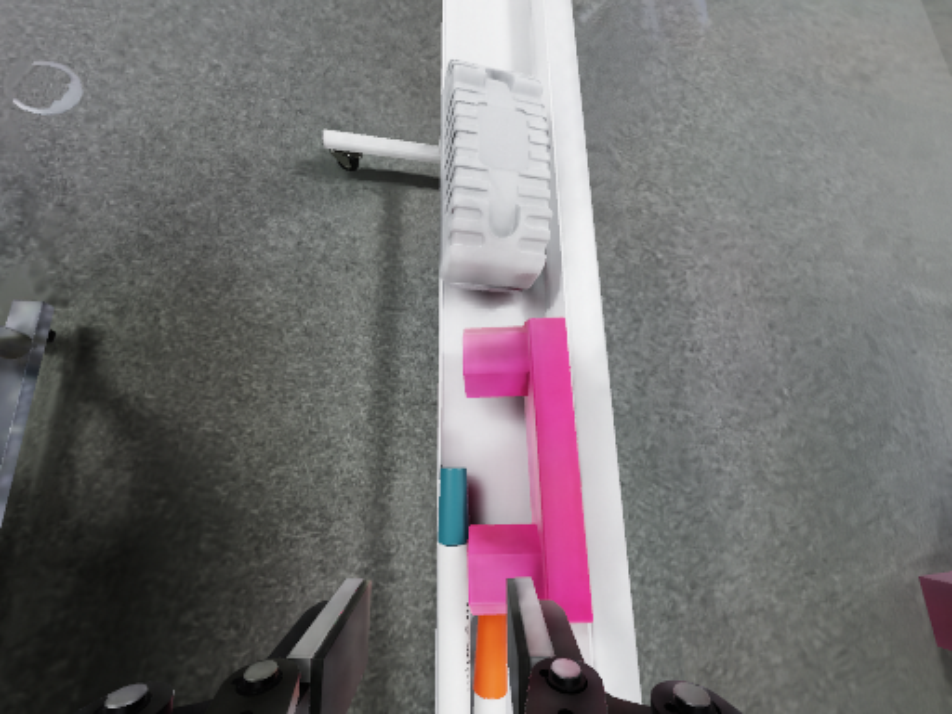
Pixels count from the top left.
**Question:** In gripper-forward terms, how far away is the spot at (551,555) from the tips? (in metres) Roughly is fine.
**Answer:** Roughly 0.05 m.

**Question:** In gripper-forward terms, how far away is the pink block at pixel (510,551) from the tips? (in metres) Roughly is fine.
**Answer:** Roughly 0.07 m.

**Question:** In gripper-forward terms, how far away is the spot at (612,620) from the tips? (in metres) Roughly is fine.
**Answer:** Roughly 0.09 m.

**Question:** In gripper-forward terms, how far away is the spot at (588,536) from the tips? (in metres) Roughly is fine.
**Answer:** Roughly 0.09 m.

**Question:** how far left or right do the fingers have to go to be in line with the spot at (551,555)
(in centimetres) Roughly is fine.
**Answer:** 4 cm right.

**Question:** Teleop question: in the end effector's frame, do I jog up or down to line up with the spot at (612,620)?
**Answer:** Down.

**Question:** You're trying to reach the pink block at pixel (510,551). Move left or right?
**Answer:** Right.

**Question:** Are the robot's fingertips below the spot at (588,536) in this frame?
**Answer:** Yes.

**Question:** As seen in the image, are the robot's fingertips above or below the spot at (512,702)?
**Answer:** Above.

